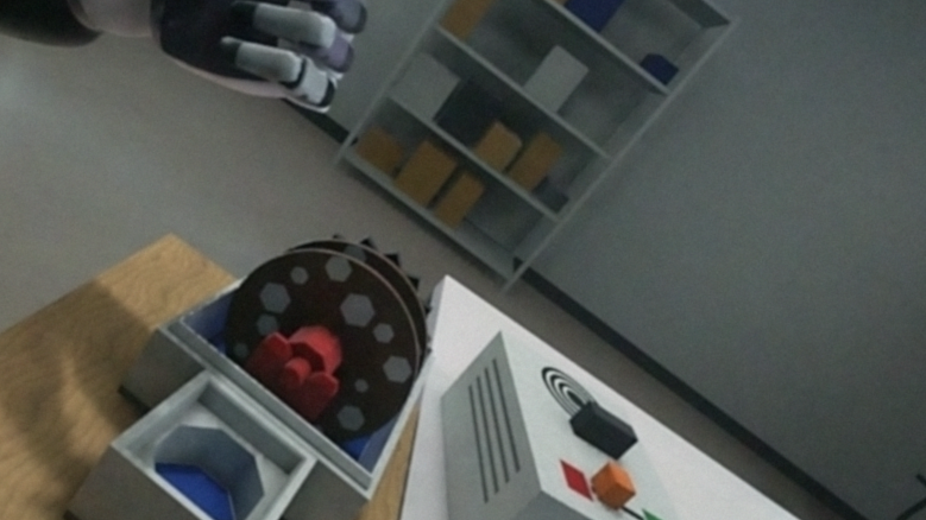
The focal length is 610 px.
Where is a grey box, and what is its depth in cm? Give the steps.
Location: (206, 465)
Edge pixels: (130, 403), (361, 509)
Apparent size = √((361 − 130)² + (509 − 403)²) = 254 px
Physical size ≈ 13.0 cm
Distance = focal length × physical size ÷ apparent size = 610 × 13.0 ÷ 254 = 31.2 cm
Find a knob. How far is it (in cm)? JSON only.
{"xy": [323, 356], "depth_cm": 30.7}
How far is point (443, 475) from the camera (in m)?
0.433
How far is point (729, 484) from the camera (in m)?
0.794
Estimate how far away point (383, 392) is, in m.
0.333
